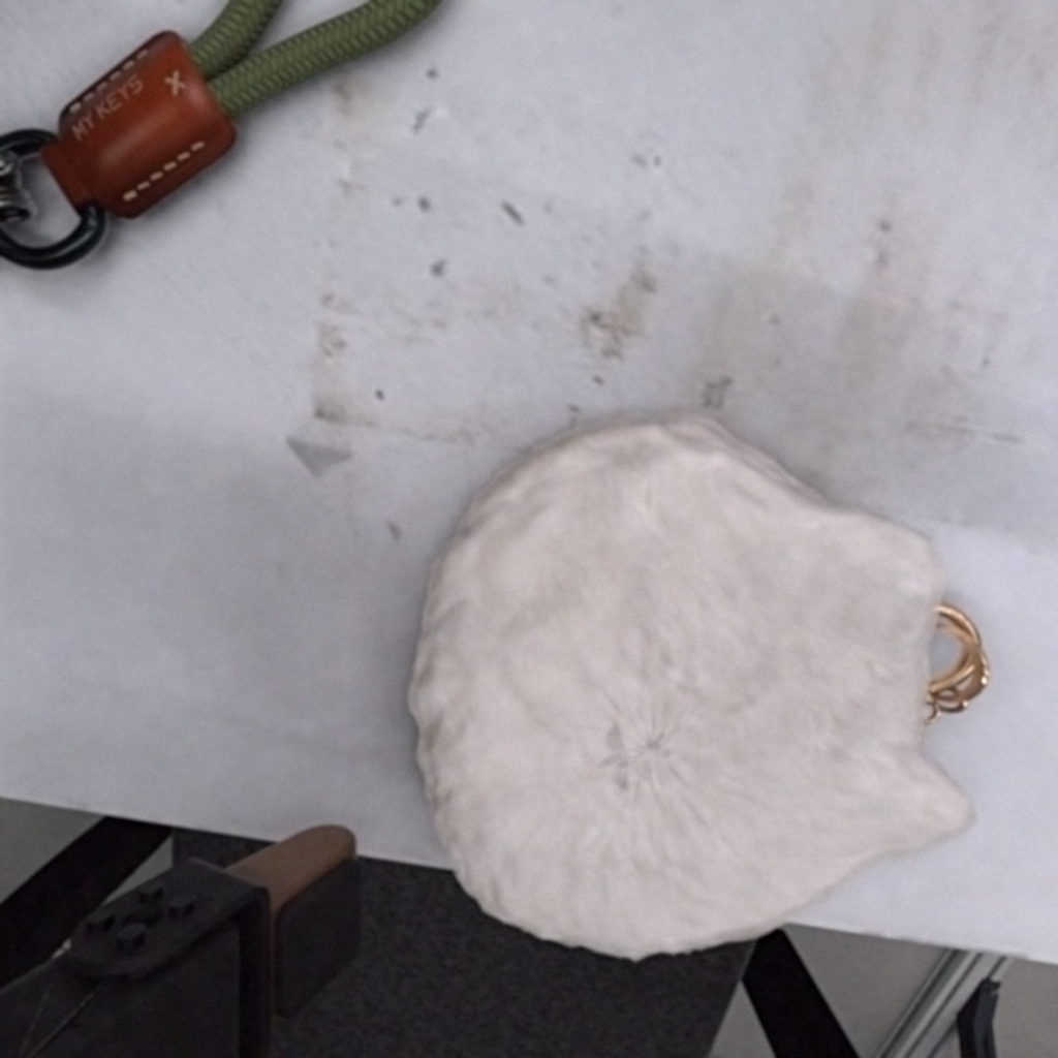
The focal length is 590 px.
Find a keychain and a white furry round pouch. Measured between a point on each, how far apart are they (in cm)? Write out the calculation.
Keychain: at (167, 116), depth ≈ 12.2 cm
White furry round pouch: at (772, 681), depth ≈ 13.6 cm
Offset in the image plane ≈ 17.6 cm
Depth offset = 13.6 − 12.2 = 1.4 cm
Straight-line distance = √(offset in the image plane² + depth offset²) = √(17.6² + 1.4²) = 17.7 cm
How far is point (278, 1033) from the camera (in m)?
0.498
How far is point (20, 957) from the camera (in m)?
0.344
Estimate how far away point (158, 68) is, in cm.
12.0
